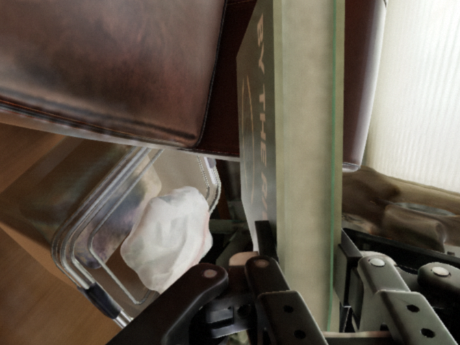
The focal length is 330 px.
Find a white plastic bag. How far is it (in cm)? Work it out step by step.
Pixel: (158, 238)
Edge pixels: (130, 267), (207, 203)
Apparent span = √((207 - 130)² + (267 - 203)²) = 100 px
Real span ≈ 20.3 cm
Distance from the camera = focal length · real span / apparent span = 330 · 20.3 / 100 = 67.0 cm
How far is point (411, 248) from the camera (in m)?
0.901
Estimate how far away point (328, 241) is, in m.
0.139
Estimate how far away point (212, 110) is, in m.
0.509
